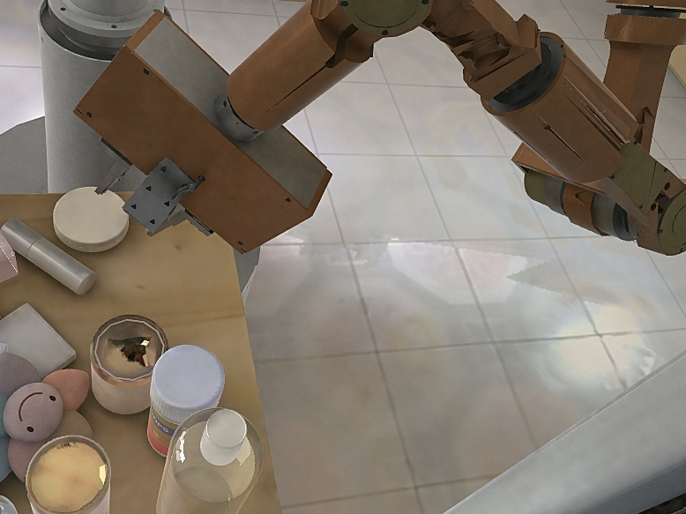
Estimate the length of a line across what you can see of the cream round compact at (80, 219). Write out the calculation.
True span ≈ 7.3 cm
Edge pixels: (52, 219), (128, 219)
Apparent span = 128 - 52 = 76 px
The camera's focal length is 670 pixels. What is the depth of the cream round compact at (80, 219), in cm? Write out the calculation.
Depth = focal length · true span / apparent span = 670 · 7.3 / 76 = 64.4 cm
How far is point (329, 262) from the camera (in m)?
1.636
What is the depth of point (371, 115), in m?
1.995
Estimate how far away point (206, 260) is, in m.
0.695
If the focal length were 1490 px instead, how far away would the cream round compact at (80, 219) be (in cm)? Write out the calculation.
Depth = focal length · true span / apparent span = 1490 · 7.3 / 76 = 143.1 cm
